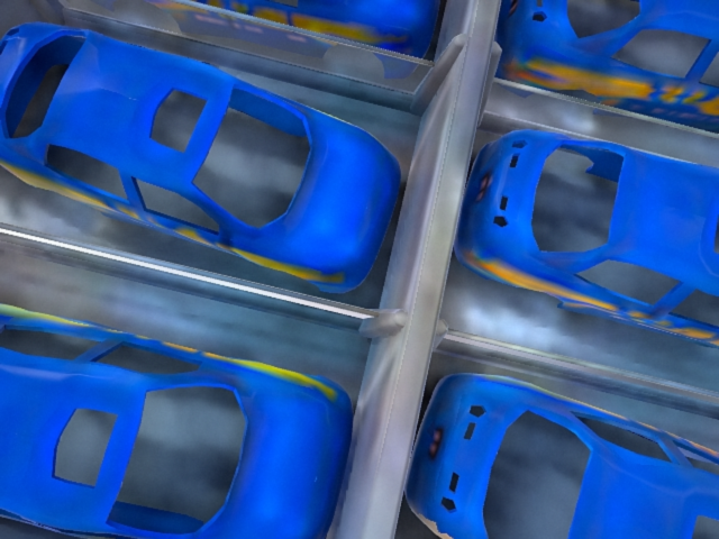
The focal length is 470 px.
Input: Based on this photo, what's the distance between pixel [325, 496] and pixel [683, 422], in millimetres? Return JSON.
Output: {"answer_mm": 120}
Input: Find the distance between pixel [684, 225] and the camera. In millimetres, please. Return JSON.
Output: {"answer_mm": 126}
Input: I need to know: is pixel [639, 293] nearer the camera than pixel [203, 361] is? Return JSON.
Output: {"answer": false}
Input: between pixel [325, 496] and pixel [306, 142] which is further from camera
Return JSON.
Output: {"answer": "pixel [306, 142]"}
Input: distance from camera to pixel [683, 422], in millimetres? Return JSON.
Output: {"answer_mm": 156}
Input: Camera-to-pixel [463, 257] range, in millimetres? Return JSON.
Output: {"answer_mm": 153}
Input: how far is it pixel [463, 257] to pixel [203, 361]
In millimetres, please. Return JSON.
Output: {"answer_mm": 85}
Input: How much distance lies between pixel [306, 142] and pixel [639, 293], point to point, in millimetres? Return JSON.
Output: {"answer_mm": 127}
